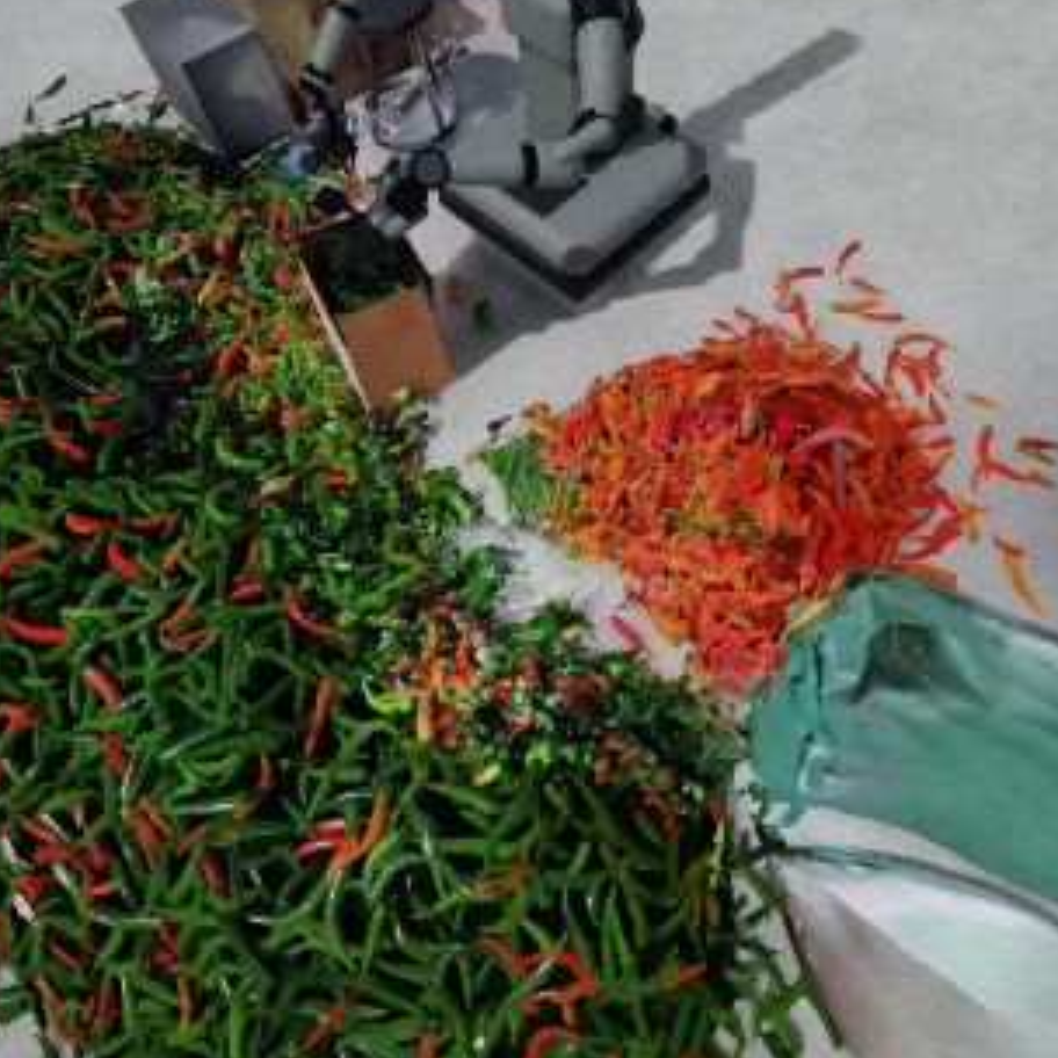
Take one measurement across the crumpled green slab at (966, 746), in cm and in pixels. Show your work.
Physical span ≈ 37.6 cm
Opposite edges: (922, 836), (1026, 628)
Span in the image = √((1026 - 922)² + (836 - 628)²) = 233 px
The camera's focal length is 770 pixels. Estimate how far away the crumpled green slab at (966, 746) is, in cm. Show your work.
Depth = focal length × physical span / span in the image = 770 × 37.6 / 233 = 124.3 cm
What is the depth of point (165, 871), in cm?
107.7
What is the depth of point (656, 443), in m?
1.482
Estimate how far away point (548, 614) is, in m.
1.431
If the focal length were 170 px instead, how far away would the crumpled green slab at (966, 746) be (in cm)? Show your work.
Depth = focal length × physical span / span in the image = 170 × 37.6 / 233 = 27.4 cm
